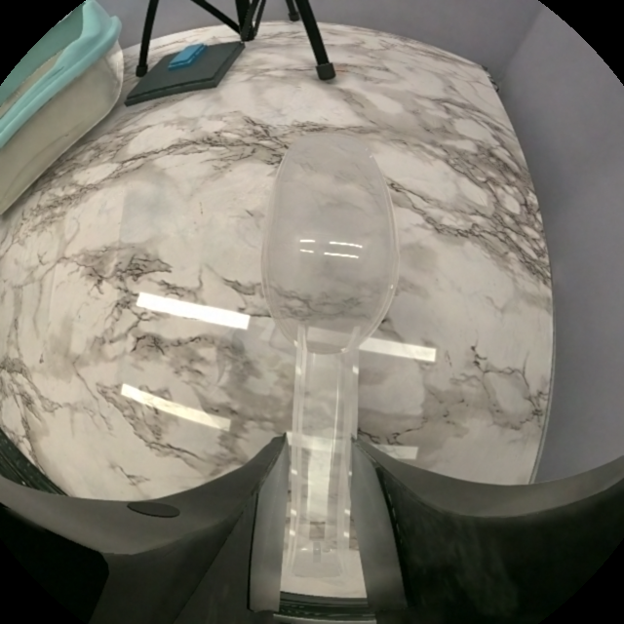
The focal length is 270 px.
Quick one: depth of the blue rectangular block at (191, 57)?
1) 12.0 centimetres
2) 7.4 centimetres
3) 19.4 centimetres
3
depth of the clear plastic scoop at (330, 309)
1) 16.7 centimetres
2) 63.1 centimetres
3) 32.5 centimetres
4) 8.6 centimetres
4
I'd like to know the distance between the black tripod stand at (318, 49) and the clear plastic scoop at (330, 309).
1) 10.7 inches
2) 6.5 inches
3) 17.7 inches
1
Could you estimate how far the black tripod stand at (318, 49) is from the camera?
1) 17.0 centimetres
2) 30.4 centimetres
1
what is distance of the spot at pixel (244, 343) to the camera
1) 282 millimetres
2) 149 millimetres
2
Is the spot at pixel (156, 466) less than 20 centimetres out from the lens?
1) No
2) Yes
2
